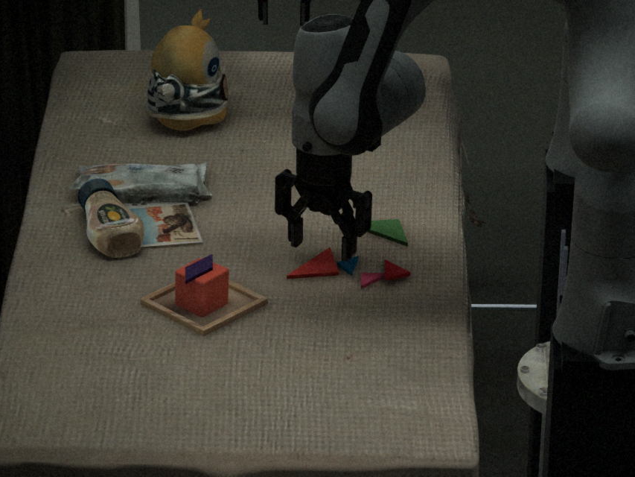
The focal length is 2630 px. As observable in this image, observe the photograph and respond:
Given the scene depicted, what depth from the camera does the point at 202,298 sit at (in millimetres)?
3471

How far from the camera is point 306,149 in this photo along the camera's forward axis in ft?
11.369

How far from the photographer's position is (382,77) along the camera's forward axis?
330.4 cm

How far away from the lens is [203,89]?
392.3 cm

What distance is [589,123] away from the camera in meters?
3.172

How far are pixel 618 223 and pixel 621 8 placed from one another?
0.946 feet

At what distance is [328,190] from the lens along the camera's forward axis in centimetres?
352.9

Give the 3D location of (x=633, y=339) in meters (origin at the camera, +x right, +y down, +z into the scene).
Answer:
(0.403, 0.129, 3.352)

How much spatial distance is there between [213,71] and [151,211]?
0.965 feet

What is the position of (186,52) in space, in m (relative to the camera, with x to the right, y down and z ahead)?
(-0.195, -0.276, 3.907)

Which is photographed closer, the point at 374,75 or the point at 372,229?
the point at 374,75

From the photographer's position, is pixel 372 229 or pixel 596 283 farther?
pixel 372 229

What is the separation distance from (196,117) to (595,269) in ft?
2.759

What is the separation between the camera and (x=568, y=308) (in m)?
3.392

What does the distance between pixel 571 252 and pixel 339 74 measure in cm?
37.8

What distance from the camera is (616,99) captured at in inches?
124.75
